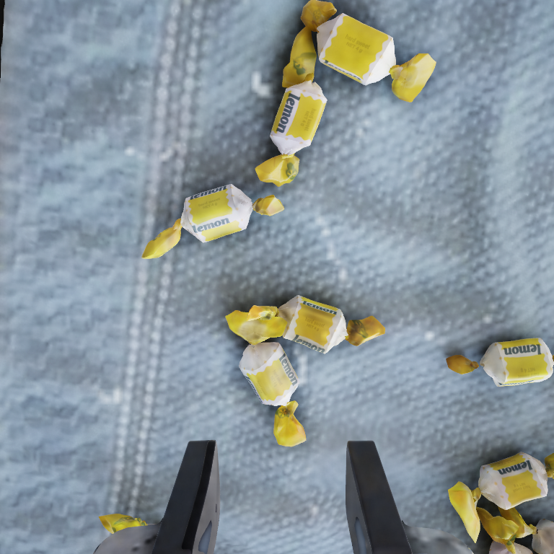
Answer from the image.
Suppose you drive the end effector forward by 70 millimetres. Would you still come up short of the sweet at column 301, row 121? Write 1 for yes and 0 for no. 0
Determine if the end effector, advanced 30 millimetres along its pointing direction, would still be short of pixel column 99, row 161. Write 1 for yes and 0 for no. 1
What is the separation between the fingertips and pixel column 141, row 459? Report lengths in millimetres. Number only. 96
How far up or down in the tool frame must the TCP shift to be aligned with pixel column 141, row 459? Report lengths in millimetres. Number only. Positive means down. +41
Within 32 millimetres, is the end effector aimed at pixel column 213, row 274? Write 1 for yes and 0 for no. 0
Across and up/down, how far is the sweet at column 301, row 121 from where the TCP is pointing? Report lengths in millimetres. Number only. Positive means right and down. [+7, -93]
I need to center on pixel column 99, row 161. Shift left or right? left
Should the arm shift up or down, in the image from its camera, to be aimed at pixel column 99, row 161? up
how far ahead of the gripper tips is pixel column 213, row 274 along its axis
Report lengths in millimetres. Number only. 64
